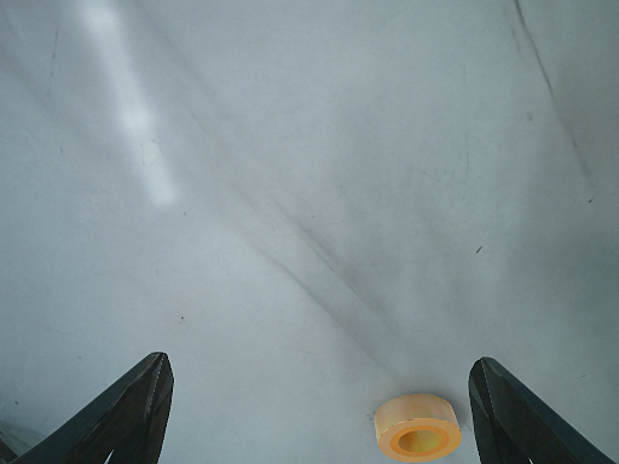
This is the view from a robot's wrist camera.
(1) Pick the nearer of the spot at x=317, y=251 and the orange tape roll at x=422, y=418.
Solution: The spot at x=317, y=251
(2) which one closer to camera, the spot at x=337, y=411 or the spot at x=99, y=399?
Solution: The spot at x=99, y=399
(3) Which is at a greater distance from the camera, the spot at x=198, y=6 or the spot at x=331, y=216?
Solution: The spot at x=331, y=216
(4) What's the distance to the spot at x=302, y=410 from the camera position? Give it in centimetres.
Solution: 22.7 centimeters
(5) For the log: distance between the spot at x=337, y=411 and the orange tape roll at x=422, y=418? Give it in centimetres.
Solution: 5.4 centimeters
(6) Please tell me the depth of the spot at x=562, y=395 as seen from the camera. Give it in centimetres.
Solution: 21.6 centimeters
